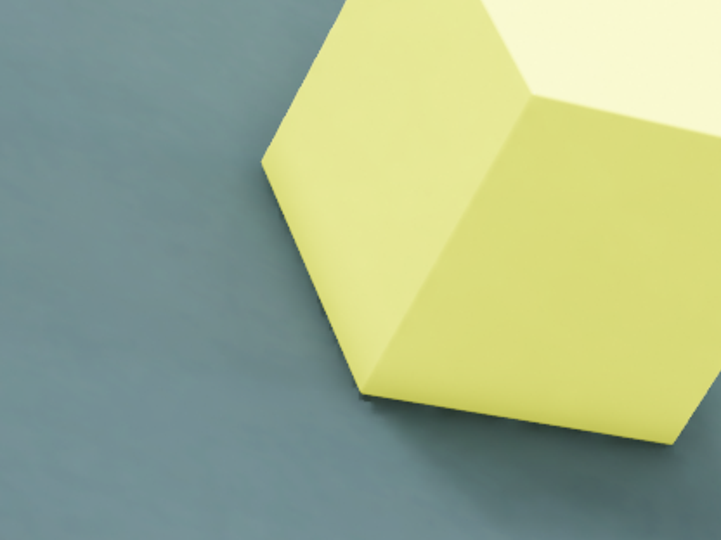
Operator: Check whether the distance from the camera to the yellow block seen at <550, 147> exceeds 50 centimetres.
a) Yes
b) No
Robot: b
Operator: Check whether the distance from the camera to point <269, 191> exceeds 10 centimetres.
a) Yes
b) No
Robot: a
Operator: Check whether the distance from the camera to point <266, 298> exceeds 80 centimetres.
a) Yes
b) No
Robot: b
